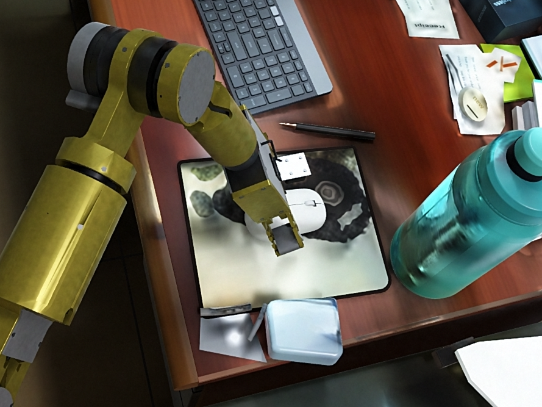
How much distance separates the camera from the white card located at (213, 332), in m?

0.847

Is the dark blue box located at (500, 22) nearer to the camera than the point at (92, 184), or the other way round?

point at (92, 184)

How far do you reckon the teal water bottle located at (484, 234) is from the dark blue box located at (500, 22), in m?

0.463

